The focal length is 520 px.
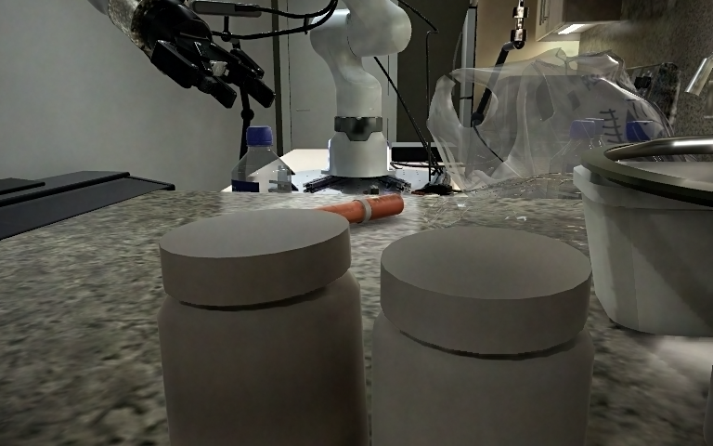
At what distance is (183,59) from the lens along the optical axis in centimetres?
58.3

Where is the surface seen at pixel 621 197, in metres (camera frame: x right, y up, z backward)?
(0.102, 0.010, -0.199)

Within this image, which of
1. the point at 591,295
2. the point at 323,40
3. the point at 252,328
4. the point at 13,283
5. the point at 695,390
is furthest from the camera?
the point at 323,40

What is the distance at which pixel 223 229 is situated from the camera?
13.0 centimetres

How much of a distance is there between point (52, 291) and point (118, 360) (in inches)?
3.95

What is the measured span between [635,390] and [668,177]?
7.2cm

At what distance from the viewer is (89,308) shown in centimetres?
24.6

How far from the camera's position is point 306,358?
0.11 meters

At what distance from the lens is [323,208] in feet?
1.25

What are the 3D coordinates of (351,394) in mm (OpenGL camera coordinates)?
(-1, -41, -125)

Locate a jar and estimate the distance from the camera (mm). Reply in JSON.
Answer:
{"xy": [253, 346], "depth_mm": 107}

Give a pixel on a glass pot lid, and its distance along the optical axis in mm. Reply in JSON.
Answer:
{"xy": [646, 167], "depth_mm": 186}

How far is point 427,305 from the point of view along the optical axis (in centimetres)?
9.1

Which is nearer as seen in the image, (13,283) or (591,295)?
(591,295)

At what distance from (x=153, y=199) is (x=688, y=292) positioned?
18.32 inches

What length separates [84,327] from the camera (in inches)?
8.89

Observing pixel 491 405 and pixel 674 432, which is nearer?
pixel 491 405

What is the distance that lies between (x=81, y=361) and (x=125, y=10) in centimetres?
57.1

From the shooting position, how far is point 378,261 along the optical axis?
1.036ft
